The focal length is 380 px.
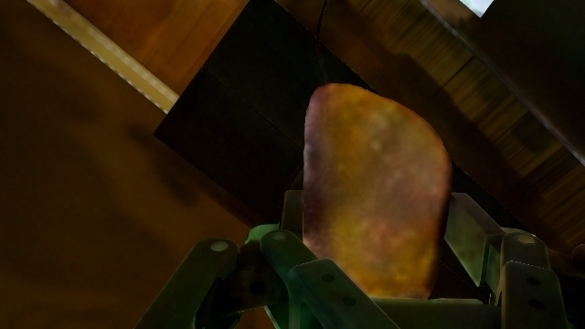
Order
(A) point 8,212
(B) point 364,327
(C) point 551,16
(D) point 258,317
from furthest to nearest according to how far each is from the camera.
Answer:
(D) point 258,317 > (A) point 8,212 > (C) point 551,16 > (B) point 364,327

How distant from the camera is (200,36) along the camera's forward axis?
1116 millimetres

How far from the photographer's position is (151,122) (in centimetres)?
100.5

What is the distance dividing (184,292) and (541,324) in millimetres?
80

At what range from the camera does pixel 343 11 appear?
1.069m

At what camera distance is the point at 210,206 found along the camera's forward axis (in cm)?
91.0

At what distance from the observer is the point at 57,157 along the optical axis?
678 mm

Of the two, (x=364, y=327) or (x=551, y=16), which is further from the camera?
(x=551, y=16)

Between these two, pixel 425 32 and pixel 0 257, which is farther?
pixel 425 32

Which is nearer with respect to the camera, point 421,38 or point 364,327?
point 364,327

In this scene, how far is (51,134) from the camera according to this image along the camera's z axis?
0.710 meters

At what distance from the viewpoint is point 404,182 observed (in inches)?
6.00

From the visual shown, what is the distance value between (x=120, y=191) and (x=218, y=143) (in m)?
0.211

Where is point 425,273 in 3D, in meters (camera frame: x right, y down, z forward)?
(0.059, 0.049, 0.167)

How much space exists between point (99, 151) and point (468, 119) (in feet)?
3.349

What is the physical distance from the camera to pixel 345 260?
0.165m

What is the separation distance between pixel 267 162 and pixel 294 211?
0.623m

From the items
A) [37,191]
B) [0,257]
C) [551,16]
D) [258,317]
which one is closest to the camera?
[551,16]

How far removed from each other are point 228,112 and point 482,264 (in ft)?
2.115

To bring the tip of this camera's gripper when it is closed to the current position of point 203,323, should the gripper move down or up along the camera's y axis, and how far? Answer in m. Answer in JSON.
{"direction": "down", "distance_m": 0.020}

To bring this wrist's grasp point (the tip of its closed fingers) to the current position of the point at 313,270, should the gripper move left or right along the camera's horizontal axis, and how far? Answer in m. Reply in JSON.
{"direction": "left", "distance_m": 0.030}

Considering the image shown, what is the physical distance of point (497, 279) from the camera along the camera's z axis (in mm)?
121

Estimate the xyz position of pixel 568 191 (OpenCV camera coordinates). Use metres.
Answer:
(0.895, 0.088, 1.220)

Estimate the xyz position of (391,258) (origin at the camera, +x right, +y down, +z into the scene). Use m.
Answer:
(0.043, 0.041, 0.164)

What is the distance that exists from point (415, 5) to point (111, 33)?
89.1 cm

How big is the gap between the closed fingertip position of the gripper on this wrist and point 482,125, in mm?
1143

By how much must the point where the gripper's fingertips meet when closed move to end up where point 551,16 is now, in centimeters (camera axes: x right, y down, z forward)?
(22.5, -16.8, 20.9)
